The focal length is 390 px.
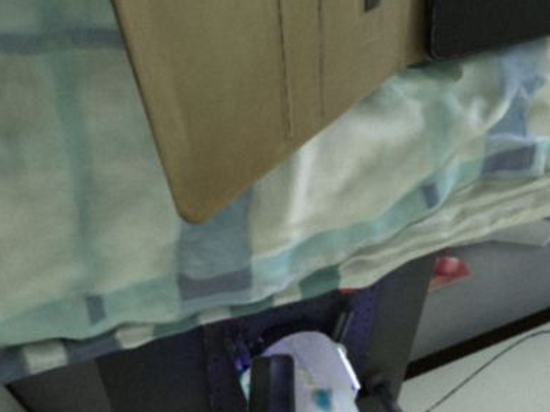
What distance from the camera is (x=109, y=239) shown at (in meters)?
0.265

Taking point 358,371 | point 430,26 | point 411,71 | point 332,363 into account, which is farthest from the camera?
point 358,371

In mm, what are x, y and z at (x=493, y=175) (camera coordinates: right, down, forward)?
(209, -29, 368)

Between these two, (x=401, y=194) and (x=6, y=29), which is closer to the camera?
(x=6, y=29)

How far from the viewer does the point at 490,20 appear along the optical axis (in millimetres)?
292

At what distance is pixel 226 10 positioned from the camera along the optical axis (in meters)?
0.142

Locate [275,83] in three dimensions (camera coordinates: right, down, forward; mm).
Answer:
(0, -56, 178)

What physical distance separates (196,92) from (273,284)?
0.220 meters

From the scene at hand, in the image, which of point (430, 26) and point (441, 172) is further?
point (441, 172)

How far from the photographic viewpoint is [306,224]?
1.045ft

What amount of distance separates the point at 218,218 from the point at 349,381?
0.422 m

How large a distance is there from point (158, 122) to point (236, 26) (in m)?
0.050

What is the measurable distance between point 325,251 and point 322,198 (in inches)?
2.11

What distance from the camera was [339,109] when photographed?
0.236 metres

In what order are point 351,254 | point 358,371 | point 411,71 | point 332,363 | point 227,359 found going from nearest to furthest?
point 411,71, point 351,254, point 332,363, point 227,359, point 358,371

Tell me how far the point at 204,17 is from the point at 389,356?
2.835ft

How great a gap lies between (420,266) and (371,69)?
562mm

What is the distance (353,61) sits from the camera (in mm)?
232

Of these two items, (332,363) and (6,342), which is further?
(332,363)

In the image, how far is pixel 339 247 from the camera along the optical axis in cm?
33.9

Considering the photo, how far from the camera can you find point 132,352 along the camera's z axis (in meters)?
0.598

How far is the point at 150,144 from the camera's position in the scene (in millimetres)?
258

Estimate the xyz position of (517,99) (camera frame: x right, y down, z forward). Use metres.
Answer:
(0.205, -0.089, 0.325)
